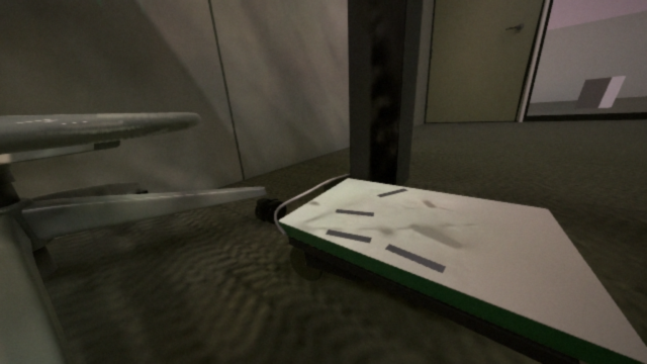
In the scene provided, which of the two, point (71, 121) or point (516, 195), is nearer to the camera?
point (71, 121)

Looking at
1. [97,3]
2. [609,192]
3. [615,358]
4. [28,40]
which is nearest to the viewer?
[615,358]

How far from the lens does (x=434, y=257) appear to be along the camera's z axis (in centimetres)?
17.9

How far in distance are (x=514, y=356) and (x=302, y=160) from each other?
104.7 centimetres

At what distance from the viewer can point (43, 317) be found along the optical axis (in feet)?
0.527

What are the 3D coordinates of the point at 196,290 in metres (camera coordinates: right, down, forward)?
(-0.201, 0.172, 0.331)

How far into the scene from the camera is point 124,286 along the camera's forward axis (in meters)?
0.349

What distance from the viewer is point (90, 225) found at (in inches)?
12.11

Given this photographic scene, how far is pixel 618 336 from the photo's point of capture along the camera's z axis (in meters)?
0.112

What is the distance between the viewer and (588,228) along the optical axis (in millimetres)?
422

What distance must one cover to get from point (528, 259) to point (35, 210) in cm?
55.0

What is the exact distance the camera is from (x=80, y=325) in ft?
0.940

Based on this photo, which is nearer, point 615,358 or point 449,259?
point 615,358

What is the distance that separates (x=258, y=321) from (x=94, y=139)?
0.261 metres

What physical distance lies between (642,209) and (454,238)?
2.144 ft

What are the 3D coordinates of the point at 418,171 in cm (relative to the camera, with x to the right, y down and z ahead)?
(38.7, -4.3, 85.8)

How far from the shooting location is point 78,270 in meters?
0.397

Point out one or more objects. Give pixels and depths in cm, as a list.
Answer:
- office chair (45, 213): 27.8 cm
